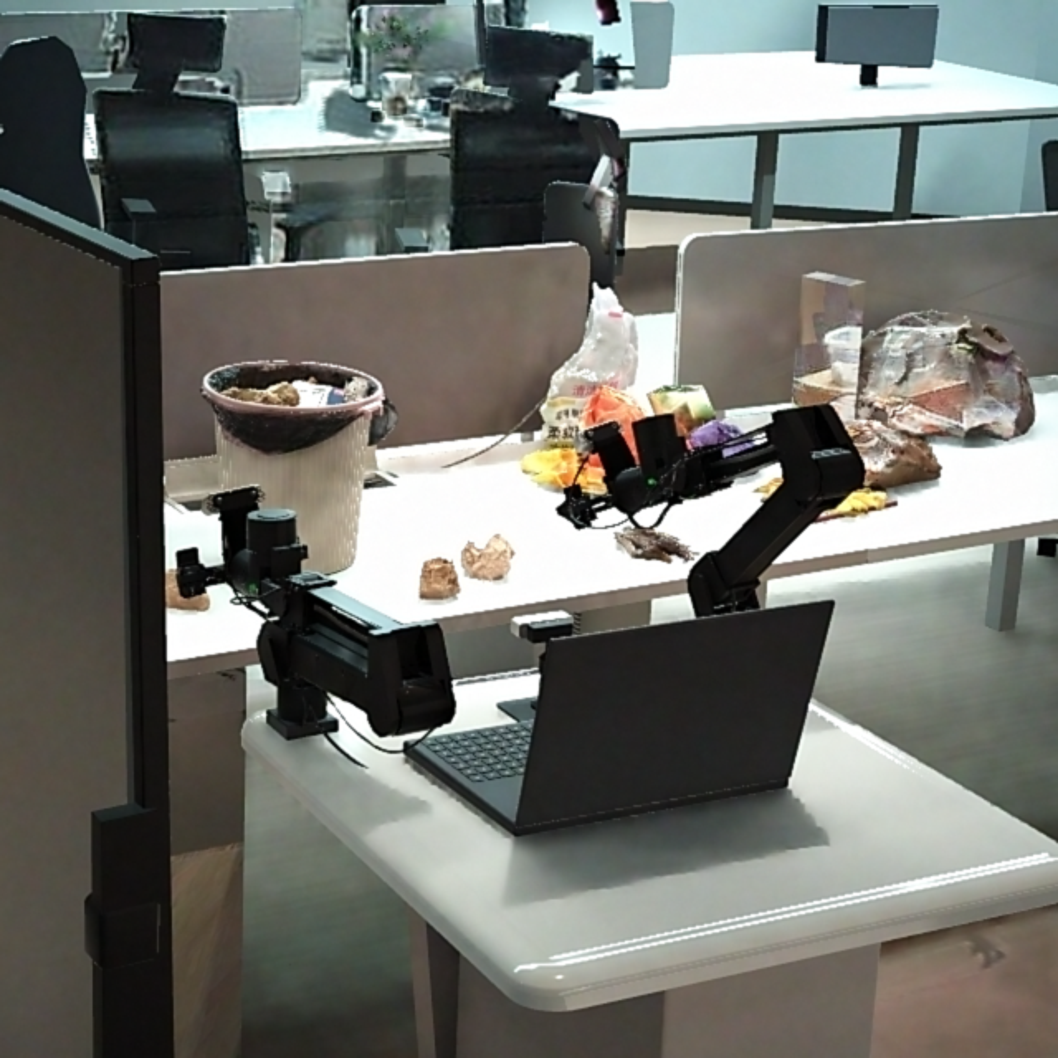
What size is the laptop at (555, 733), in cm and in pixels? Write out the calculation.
Actual span ≈ 46.7 cm
Edge pixels: (411, 760), (813, 687)
Span in the image = sqrt((813 - 411)^2 + (760 - 687)^2) = 409 px
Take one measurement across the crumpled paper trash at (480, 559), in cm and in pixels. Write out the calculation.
Actual span ≈ 8.0 cm
Edge pixels: (461, 564), (515, 552)
Span in the image = sqrt((515 - 461)^2 + (564 - 552)^2) = 55 px
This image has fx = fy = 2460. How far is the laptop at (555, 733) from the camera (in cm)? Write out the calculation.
Distance = focal length * actual span / span in the image = 2460 * 46.7 / 409 = 280.9 cm
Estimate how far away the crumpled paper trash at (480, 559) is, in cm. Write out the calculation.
Distance = focal length * actual span / span in the image = 2460 * 8.0 / 55 = 357.8 cm
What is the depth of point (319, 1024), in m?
3.738
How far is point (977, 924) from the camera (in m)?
4.162
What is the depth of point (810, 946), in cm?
247.6
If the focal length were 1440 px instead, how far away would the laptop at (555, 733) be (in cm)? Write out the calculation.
Distance = focal length * actual span / span in the image = 1440 * 46.7 / 409 = 164.4 cm
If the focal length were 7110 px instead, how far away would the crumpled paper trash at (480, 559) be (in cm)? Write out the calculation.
Distance = focal length * actual span / span in the image = 7110 * 8.0 / 55 = 1034.2 cm
